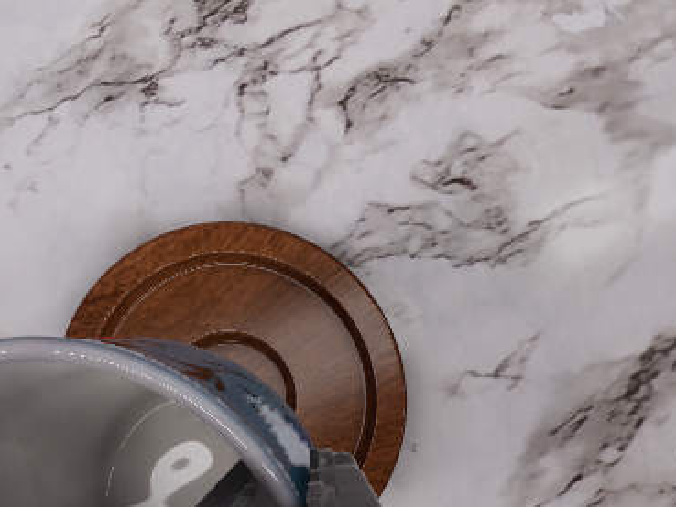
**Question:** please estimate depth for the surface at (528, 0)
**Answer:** ~27.6 centimeters.

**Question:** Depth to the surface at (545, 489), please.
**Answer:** ~27.0 centimeters.

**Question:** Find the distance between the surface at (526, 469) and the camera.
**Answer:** ~27.0 centimeters.

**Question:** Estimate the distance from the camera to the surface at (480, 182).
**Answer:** ~27.5 centimeters.

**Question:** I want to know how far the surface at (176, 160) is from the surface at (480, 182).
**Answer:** ~9.8 centimeters.

